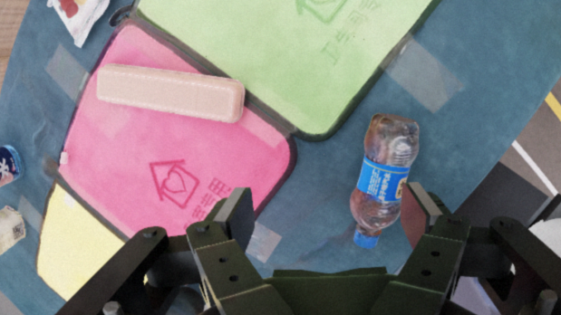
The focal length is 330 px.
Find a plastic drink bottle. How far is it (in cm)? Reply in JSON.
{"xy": [398, 146], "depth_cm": 32.2}
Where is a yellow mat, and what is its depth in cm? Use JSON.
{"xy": [72, 230], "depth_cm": 44.0}
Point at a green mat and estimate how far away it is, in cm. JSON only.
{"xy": [251, 5], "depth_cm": 34.5}
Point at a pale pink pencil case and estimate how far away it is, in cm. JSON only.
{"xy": [202, 94], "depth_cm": 34.4}
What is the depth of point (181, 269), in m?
0.10
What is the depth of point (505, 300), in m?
0.09
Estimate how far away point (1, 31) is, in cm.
71.1
